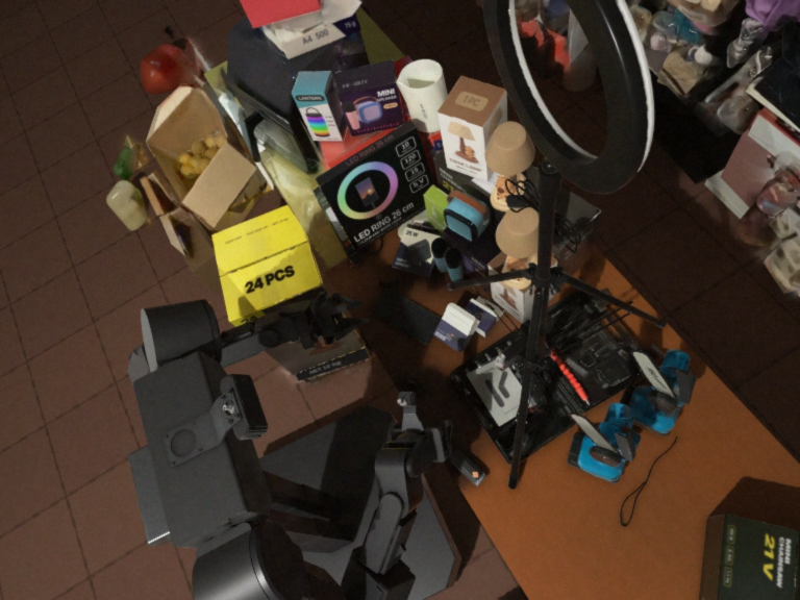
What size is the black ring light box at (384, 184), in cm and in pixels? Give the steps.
Real span ~ 25.5 cm
Edge pixels: (335, 215), (426, 159)
Apparent span = sqrt((426 - 335)**2 + (215 - 159)**2) = 107 px
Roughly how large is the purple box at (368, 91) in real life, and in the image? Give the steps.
Real span ~ 15.7 cm
Edge pixels: (363, 65), (376, 132)
Apparent span = sqrt((376 - 363)**2 + (132 - 65)**2) = 68 px
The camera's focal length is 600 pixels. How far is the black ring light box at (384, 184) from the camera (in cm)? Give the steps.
Distance from the camera = focal length * real span / apparent span = 600 * 25.5 / 107 = 143.0 cm
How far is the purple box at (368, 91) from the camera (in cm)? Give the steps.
Distance from the camera = focal length * real span / apparent span = 600 * 15.7 / 68 = 138.5 cm
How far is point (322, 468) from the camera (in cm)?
195.9
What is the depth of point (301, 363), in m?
2.309
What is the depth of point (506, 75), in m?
0.671
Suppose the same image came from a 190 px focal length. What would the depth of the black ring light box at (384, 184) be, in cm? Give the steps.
Distance from the camera = focal length * real span / apparent span = 190 * 25.5 / 107 = 45.3 cm
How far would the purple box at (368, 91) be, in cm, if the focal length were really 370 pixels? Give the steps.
Distance from the camera = focal length * real span / apparent span = 370 * 15.7 / 68 = 85.4 cm
